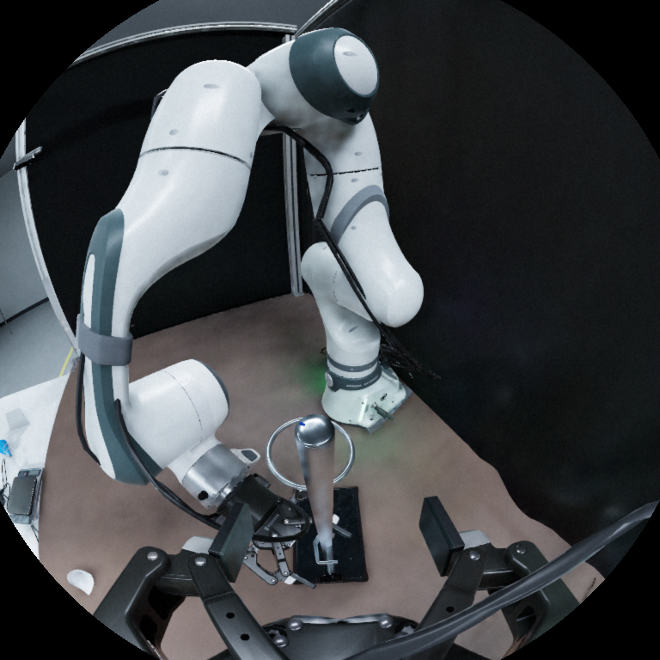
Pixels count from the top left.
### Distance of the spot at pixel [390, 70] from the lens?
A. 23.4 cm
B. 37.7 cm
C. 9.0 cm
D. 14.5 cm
B

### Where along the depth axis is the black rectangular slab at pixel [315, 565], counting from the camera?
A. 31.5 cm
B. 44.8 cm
A

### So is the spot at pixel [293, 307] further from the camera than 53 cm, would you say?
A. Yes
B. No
A

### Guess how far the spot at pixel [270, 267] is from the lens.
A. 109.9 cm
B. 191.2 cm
A

